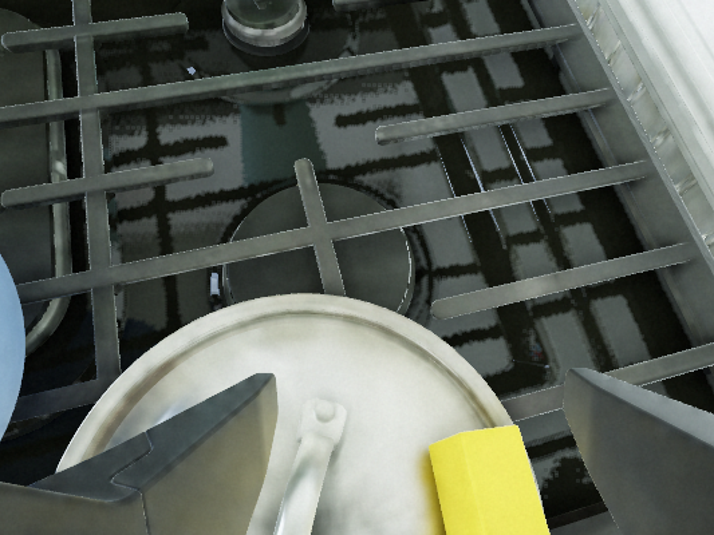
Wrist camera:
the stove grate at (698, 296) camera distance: 0.24 m
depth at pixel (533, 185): 0.26 m
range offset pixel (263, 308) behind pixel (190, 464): 0.16 m
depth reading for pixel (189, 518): 0.07 m
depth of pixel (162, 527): 0.06 m
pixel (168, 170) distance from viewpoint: 0.25 m
